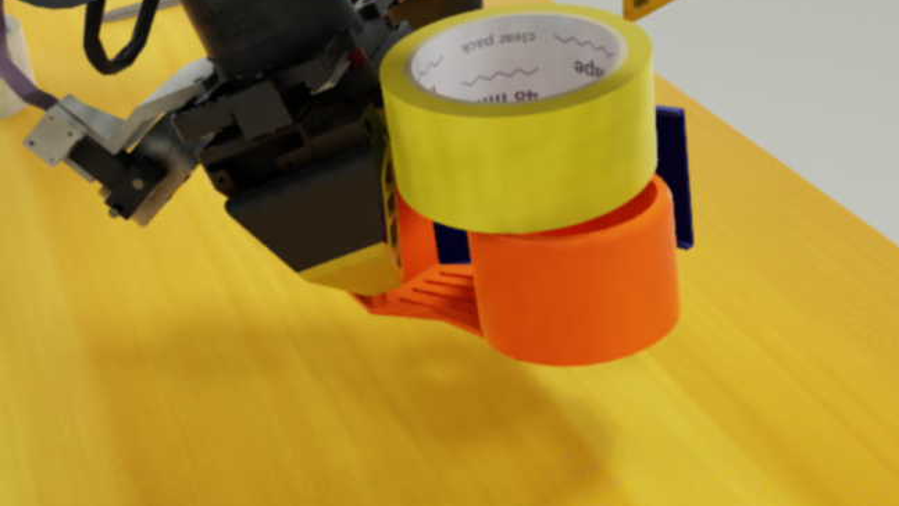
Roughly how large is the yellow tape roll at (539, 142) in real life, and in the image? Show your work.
Physical size ≈ 9.4 cm
Opposite edges: (389, 133), (654, 103)
Size in pixels = √((654 − 389)² + (133 − 103)²) = 267 px
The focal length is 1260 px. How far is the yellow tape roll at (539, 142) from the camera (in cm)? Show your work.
Depth = focal length × physical size / size in pixels = 1260 × 9.4 / 267 = 44.4 cm
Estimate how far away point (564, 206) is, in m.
0.430
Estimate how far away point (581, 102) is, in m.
0.417
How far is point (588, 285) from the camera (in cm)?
42.7
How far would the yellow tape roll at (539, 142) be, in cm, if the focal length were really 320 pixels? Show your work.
Depth = focal length × physical size / size in pixels = 320 × 9.4 / 267 = 11.3 cm
